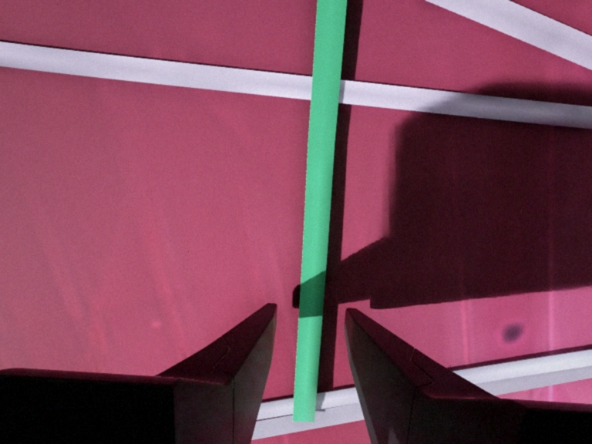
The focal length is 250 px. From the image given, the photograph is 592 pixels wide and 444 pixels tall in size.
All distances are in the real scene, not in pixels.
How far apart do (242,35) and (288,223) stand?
0.072 metres

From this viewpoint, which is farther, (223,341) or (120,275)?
(120,275)

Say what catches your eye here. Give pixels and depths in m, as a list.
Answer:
- green strip [321,110]: 0.092 m
- white strip [231,81]: 0.091 m

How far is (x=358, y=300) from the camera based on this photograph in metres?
0.111

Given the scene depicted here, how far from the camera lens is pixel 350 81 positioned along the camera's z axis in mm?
92

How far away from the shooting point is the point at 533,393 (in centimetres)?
12.2

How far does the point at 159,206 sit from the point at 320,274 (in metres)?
0.071

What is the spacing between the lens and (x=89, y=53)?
89 mm

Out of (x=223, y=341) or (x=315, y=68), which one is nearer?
(x=223, y=341)

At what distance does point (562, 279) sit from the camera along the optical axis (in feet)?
0.365

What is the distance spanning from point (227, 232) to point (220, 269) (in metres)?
0.017

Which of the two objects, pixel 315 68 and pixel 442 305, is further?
pixel 442 305

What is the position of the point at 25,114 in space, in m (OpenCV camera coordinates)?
(-0.103, -0.041, 0.094)

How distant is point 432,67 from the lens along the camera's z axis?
0.094 metres

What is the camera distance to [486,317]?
11.4cm

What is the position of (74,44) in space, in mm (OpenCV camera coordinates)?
(-81, -65, 90)

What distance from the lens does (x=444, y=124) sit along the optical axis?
3.86 inches

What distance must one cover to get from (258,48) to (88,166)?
8.0 cm
